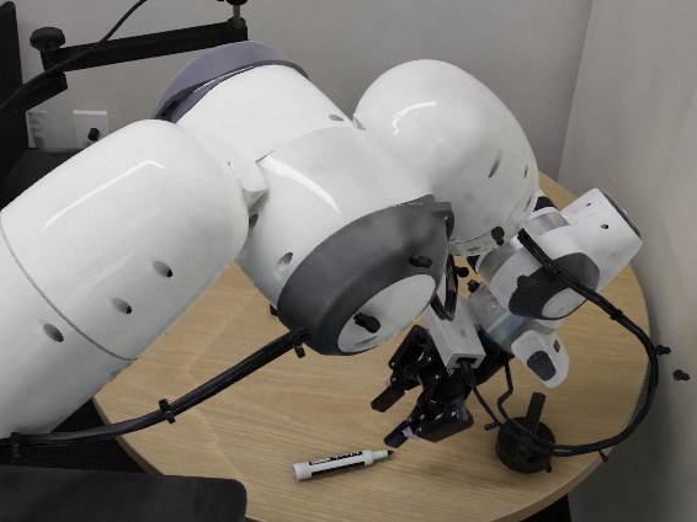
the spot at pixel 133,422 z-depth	55 centimeters.
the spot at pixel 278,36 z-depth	190 centimeters.
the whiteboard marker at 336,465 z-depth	117 centimeters.
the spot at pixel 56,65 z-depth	115 centimeters.
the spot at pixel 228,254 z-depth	55 centimeters.
